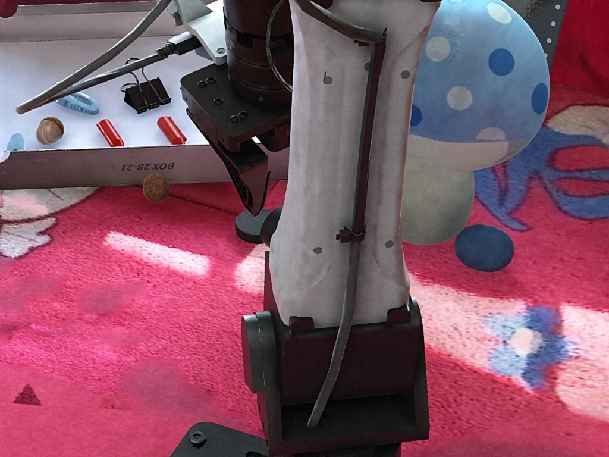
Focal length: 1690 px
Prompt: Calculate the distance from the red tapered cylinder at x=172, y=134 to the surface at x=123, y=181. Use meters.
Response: 0.06

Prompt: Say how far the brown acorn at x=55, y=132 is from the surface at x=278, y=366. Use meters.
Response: 0.43

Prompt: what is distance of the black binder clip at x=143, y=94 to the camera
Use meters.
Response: 1.26

